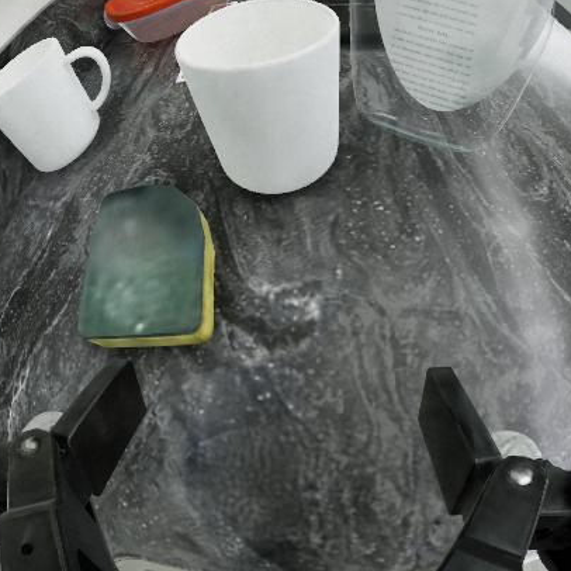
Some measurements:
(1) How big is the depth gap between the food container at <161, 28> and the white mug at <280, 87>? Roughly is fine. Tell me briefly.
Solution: 16 centimetres more distance.
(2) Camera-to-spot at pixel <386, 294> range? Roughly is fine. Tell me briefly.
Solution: The depth is 17 centimetres.
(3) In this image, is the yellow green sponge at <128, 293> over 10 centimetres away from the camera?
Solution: yes
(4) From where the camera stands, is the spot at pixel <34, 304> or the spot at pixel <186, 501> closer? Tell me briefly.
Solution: It's the spot at pixel <186, 501>.
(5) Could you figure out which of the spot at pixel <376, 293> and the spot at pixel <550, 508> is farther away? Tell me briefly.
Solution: It would be the spot at pixel <376, 293>.
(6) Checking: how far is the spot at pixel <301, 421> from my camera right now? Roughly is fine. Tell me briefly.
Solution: Close to 15 centimetres.
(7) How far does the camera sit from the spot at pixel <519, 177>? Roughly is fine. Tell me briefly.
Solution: Maybe 18 centimetres.
